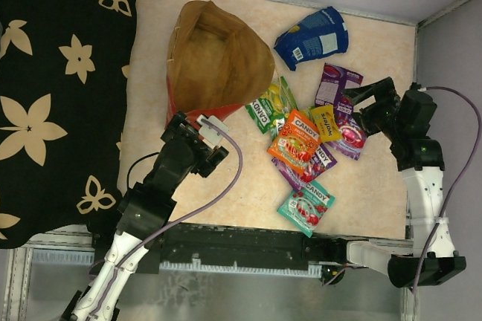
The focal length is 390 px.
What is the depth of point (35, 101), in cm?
81.8
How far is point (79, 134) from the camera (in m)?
0.91
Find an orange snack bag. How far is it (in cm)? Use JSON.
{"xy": [298, 142], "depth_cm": 114.7}
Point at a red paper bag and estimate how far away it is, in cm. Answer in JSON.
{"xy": [244, 66], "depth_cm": 106.1}
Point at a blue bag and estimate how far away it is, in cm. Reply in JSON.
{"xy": [332, 33], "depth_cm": 121.0}
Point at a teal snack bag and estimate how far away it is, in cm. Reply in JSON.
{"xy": [299, 212], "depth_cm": 116.0}
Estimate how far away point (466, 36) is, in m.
1.17
